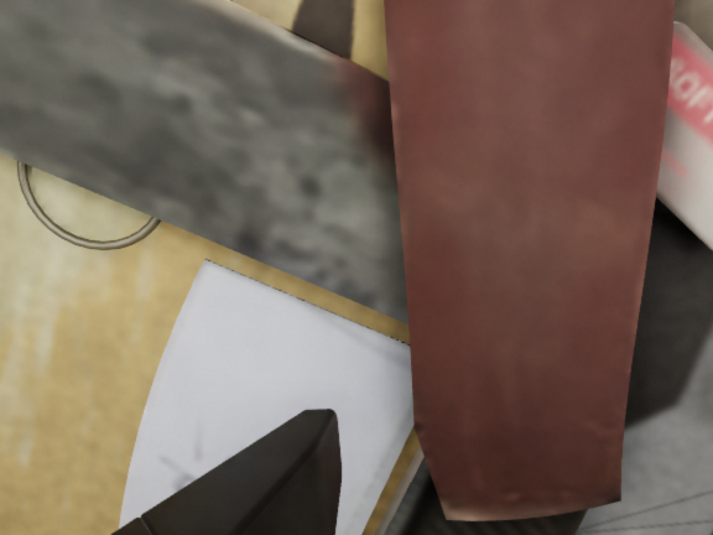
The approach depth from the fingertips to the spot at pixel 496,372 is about 2 cm.
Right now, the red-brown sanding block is 4 cm from the gripper tips.
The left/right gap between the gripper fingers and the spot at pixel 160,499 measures 6 cm left.
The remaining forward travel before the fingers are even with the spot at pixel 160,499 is 3 cm.
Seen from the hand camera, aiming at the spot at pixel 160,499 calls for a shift down.
